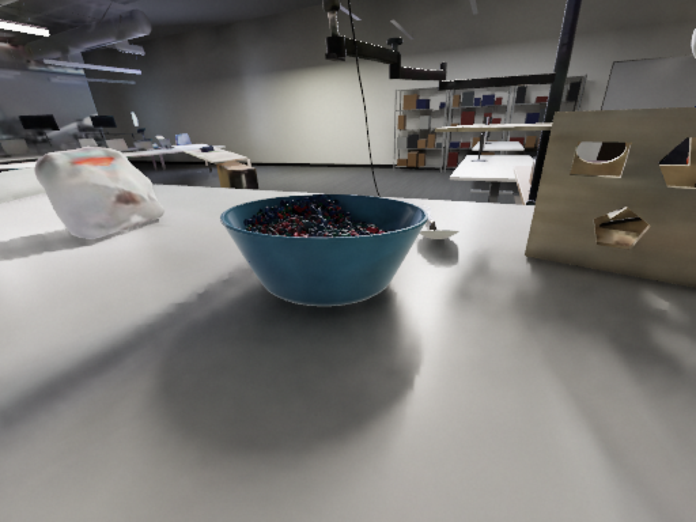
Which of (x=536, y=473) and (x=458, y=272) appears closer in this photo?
(x=536, y=473)

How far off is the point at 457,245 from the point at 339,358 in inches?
9.33

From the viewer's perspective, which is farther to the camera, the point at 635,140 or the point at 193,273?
the point at 193,273

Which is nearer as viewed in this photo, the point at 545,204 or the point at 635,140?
the point at 635,140

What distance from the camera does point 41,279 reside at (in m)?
0.333

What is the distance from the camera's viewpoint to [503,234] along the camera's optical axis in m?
0.408

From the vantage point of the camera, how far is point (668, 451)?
0.140 meters

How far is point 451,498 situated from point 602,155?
1535 millimetres

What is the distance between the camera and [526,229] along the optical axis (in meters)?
0.424

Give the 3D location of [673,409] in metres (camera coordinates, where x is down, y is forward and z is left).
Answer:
(0.076, 0.160, -0.166)

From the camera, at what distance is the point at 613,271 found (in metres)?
0.297

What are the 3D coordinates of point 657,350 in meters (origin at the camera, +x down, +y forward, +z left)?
(0.057, 0.200, -0.198)

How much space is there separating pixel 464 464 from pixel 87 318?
29.5cm

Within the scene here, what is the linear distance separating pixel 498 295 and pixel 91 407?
0.292 m

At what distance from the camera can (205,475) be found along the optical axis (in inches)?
5.45

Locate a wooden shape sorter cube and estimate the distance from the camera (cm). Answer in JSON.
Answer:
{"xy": [577, 230], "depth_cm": 30.3}

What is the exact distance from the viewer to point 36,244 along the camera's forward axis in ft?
1.448

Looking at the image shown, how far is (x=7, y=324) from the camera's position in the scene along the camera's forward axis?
0.838ft

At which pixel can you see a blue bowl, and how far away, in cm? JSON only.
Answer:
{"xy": [306, 264], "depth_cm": 21.0}
